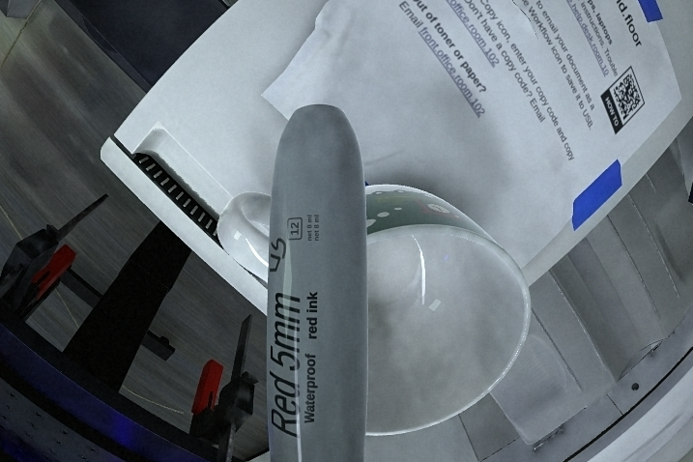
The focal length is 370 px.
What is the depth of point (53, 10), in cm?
90.7
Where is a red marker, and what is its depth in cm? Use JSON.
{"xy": [303, 407], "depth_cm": 6.4}
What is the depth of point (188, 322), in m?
1.417
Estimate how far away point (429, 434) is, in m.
1.153
